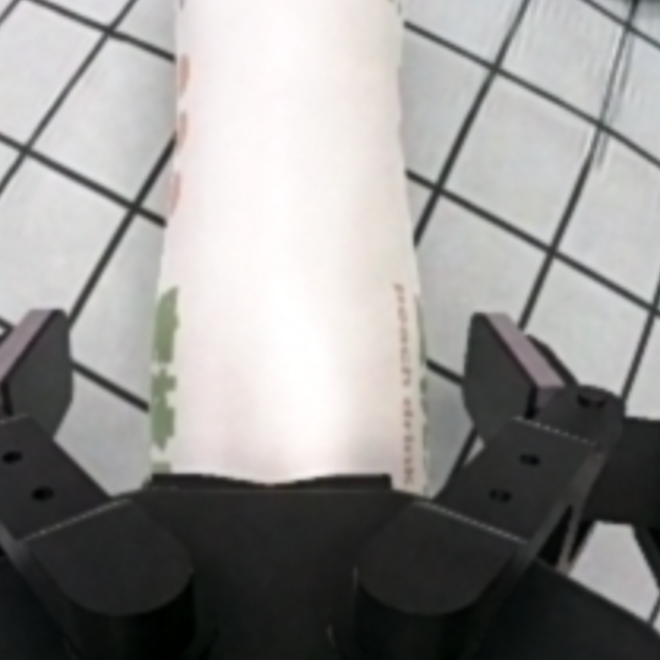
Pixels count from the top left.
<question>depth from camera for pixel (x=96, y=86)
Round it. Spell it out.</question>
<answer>Eight inches.</answer>
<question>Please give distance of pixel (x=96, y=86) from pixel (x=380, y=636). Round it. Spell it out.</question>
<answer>Seven inches.</answer>
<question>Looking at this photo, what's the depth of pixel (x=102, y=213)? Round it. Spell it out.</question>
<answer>Seven inches.</answer>
